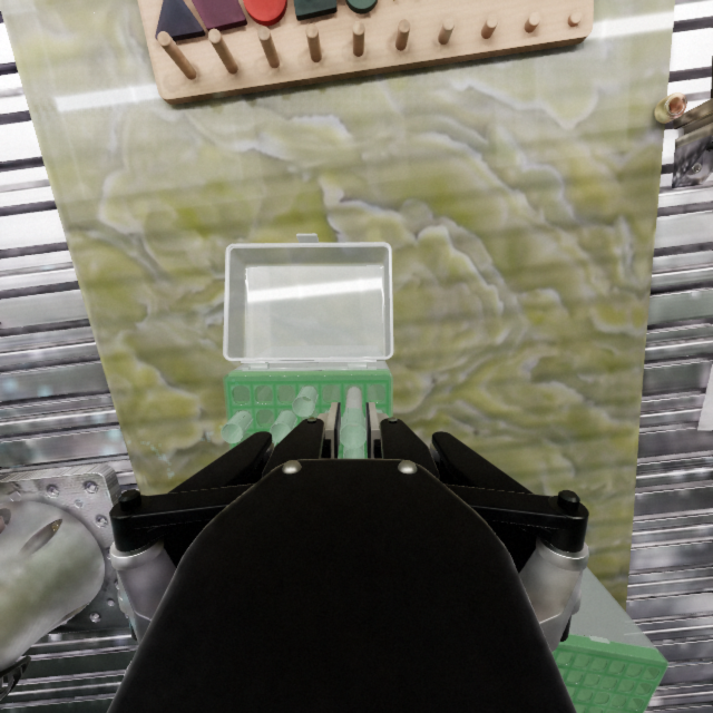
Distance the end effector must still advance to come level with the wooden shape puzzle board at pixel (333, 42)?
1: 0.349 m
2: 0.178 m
2
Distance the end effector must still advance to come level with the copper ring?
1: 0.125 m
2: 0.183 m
2
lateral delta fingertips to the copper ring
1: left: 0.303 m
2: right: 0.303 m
2
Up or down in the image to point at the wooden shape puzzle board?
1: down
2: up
2
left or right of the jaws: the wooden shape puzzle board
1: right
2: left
2
